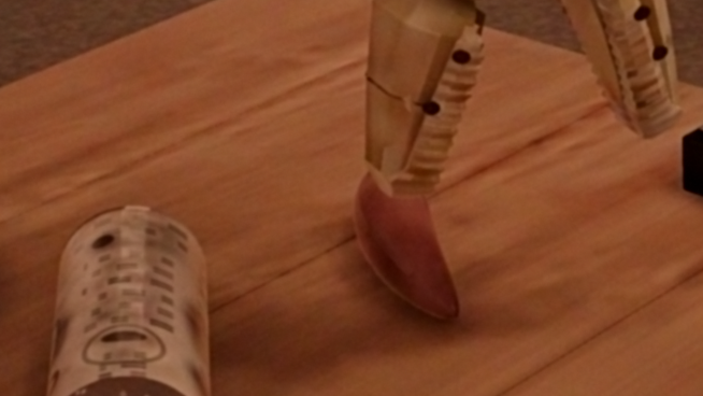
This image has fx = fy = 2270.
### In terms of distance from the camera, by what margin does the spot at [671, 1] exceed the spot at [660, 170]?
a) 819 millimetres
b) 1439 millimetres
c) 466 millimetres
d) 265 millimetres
b

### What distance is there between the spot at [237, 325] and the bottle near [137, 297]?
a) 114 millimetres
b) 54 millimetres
a

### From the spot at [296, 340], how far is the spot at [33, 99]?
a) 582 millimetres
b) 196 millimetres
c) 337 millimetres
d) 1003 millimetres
c

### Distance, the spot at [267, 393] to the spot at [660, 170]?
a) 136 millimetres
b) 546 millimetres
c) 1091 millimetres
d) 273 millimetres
d

